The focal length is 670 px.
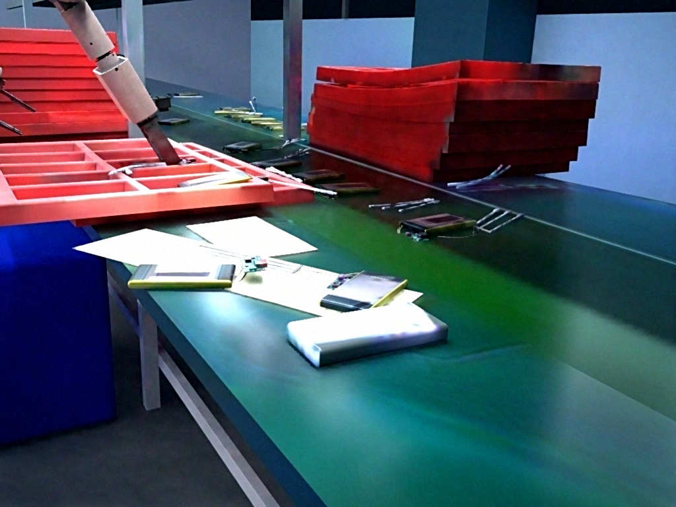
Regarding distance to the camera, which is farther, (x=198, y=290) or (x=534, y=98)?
(x=534, y=98)

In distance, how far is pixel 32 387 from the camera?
1.691m

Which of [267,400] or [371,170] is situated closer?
[267,400]

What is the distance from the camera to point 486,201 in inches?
48.02

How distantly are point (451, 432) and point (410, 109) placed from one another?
3.335 feet

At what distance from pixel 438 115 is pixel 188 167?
19.56 inches

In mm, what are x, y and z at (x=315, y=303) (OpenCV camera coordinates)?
(-24, 52, 705)

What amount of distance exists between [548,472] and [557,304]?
12.74 inches

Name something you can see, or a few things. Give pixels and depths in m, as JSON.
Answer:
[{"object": "stacked tray", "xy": [88, 106], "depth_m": 1.649}]

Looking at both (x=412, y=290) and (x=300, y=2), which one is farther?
(x=300, y=2)

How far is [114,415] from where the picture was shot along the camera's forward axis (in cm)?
183.5

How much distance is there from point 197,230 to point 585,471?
650 millimetres

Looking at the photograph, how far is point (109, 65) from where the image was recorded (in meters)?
1.126

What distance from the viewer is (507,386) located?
1.811ft

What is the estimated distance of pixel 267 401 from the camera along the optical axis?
0.514 meters

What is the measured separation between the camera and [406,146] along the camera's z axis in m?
1.425

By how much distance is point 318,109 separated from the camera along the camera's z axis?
1745 mm

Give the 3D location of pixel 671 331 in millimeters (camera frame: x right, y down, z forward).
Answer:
(336, 79, 675)
